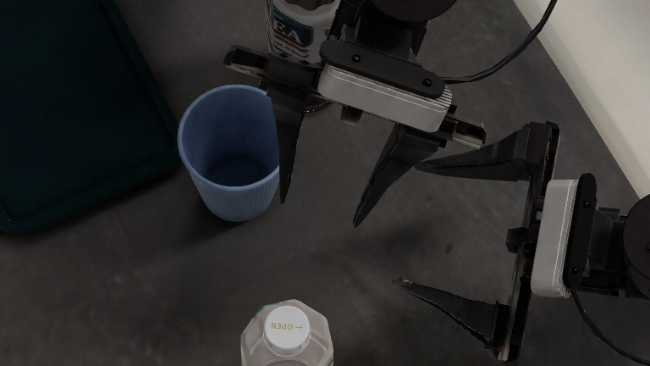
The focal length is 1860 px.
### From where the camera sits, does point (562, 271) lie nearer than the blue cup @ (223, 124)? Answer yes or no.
Yes.

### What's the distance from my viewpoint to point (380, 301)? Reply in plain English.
The depth of point (380, 301) is 1.42 meters.

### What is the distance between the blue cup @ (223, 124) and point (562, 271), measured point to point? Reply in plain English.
distance from the blue cup @ (223, 124) to point (562, 271) is roughly 0.33 meters

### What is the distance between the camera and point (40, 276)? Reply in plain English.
From the lens, point (40, 276) is about 1.42 meters away.

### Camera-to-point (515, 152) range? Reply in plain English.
The distance between the camera and point (515, 152) comes out to 1.28 meters.

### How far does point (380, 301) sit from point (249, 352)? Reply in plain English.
The distance separating point (249, 352) and point (380, 301) is roughly 0.22 meters.

